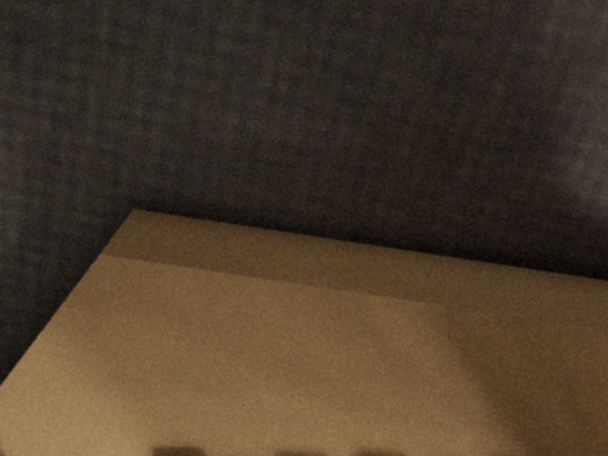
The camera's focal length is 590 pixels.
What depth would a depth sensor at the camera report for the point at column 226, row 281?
approximately 7.8cm
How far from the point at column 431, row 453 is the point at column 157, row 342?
approximately 4.4cm
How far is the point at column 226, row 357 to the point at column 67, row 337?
approximately 2.2cm
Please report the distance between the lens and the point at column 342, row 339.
approximately 8.1cm
